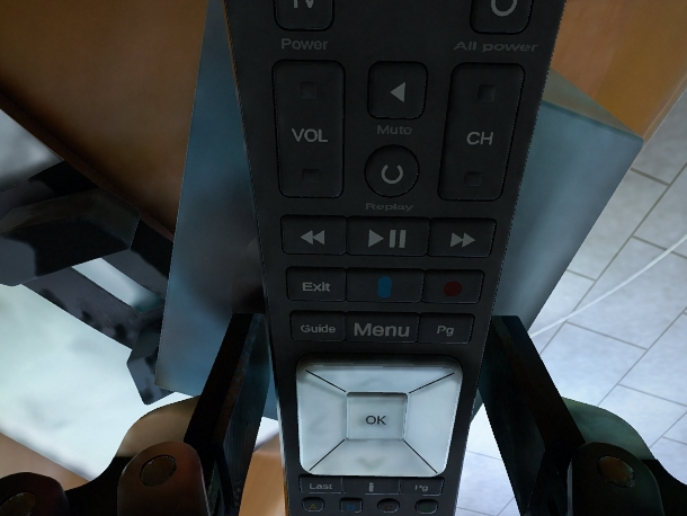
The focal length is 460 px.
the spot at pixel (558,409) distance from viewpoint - 0.08 metres
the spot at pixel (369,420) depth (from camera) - 0.10 metres
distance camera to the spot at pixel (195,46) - 0.23 metres
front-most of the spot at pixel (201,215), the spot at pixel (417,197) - The spot at pixel (417,197)
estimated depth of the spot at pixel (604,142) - 0.12 metres
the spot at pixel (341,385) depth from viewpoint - 0.10 metres
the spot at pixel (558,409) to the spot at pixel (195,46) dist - 0.23 metres
